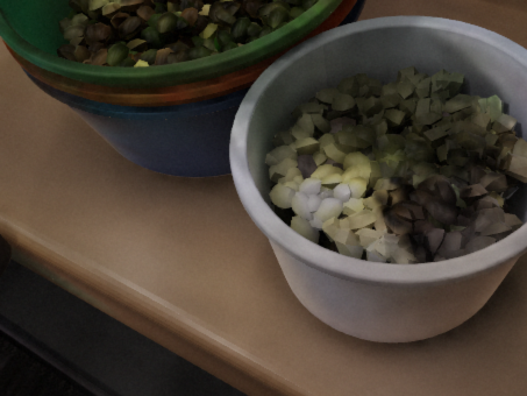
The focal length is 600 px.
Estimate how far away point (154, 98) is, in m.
0.16
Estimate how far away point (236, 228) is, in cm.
20.3
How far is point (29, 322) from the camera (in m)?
1.30
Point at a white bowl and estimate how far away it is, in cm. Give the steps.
Pixel: (354, 303)
Opposite edges: (285, 277), (518, 44)
Span in pixels = sqrt((518 - 285)^2 + (277 - 44)^2) = 330 px
Actual span: about 8.6 cm
Distance from the camera = focal length * actual span / span in pixels = 600 * 8.6 / 330 = 15.6 cm
